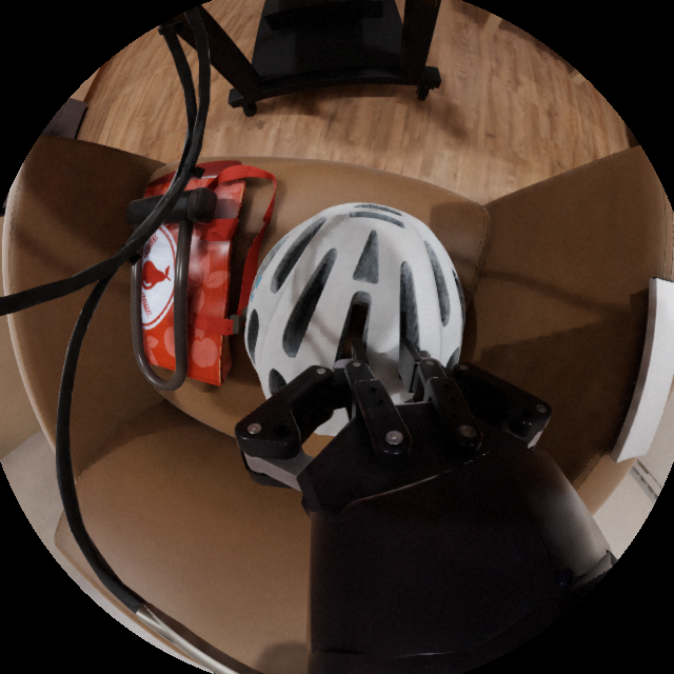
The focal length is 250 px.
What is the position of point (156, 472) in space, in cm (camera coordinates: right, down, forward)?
(-31.1, 23.3, 30.1)

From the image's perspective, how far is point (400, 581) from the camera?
0.87 inches

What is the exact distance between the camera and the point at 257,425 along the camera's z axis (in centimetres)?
7.9

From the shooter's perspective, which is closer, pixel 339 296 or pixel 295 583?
pixel 339 296

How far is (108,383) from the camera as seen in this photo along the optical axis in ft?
1.070

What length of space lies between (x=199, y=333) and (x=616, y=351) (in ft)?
1.268

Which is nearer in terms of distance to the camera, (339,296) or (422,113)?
(339,296)

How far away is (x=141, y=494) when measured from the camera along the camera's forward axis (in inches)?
10.10

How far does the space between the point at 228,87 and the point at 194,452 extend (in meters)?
1.227

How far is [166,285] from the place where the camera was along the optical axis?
0.910 ft

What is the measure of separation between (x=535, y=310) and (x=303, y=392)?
18.9 centimetres

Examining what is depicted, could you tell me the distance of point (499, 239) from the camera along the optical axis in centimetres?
23.1

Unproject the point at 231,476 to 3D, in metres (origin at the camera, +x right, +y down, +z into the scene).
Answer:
(-0.180, 0.237, 0.348)

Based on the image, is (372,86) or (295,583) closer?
(295,583)

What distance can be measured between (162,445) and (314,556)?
1.553ft

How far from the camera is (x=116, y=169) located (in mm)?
212

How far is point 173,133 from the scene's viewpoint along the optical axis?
2.062 ft

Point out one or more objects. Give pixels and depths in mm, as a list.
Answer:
- black lock (193, 210): 211 mm
